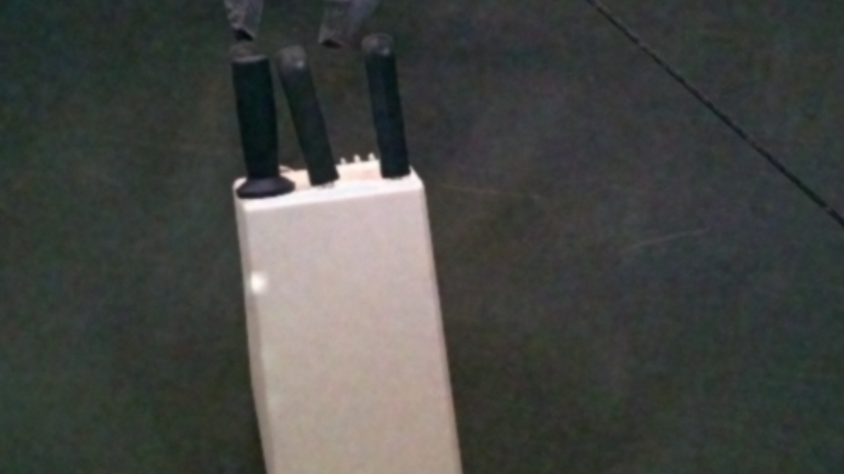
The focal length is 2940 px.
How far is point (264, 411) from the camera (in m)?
1.16
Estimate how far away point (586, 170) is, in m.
1.34
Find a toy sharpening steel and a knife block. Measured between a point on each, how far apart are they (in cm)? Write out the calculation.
Toy sharpening steel: at (253, 92), depth ≈ 112.6 cm
Knife block: at (348, 372), depth ≈ 113.9 cm
Gap across the image ≈ 11.4 cm
Depth gap = 113.9 - 112.6 = 1.3 cm
Distance = √(gap across the image² + depth gap²) = √(11.4² + 1.3²) = 11.5 cm
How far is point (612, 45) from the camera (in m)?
1.41
